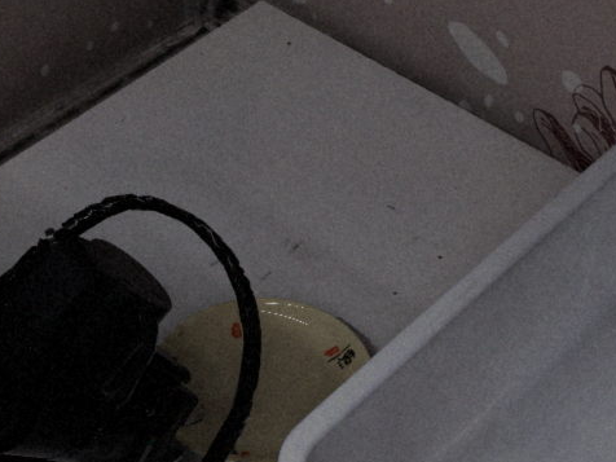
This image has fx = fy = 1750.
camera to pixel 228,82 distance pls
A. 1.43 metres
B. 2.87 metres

A

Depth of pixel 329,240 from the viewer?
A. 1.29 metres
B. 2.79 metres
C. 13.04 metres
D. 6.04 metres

A

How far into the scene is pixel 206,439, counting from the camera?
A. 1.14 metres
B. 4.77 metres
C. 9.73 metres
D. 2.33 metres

A

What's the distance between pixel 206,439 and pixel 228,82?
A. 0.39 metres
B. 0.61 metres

A

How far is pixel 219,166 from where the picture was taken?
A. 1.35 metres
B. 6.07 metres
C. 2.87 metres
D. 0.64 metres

A

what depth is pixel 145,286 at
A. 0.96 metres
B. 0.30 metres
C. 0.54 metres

A

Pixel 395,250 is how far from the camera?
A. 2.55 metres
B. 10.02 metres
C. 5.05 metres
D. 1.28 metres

D

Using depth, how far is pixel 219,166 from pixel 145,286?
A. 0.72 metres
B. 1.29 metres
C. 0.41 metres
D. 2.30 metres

C

